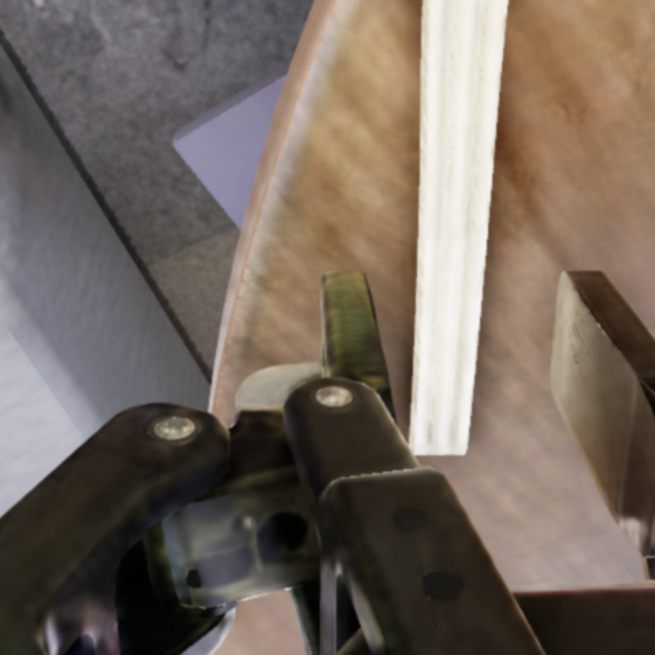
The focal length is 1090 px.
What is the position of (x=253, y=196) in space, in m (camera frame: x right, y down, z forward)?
(-0.014, -0.024, 0.200)

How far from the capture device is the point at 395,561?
92 millimetres

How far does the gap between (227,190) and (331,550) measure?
0.555 metres

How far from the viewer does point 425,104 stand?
0.567ft

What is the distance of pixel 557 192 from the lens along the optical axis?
0.186 m

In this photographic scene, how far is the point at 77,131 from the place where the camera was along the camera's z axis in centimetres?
128.4

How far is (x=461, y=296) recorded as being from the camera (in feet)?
0.621

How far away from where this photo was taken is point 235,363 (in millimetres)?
200

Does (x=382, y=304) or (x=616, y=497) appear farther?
(x=382, y=304)

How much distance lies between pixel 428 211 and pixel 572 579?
3.68 inches

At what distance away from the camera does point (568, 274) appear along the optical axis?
16.6 cm

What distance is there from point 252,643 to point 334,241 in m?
0.096

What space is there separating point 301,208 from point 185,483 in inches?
3.22

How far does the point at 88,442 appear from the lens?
0.116 meters

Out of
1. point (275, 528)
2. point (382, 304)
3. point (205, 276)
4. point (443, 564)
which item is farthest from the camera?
point (205, 276)

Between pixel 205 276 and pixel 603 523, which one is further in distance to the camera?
pixel 205 276

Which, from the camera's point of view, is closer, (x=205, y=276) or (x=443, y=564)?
(x=443, y=564)

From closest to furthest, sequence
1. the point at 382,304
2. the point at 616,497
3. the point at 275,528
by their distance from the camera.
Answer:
the point at 275,528, the point at 616,497, the point at 382,304

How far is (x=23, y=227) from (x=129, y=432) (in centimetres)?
95.1

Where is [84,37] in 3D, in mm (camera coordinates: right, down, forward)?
(-279, -333, 1229)

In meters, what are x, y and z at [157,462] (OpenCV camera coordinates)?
(-0.018, 0.014, 0.113)

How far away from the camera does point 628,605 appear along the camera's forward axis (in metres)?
0.098

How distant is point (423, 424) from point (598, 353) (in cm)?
5.7
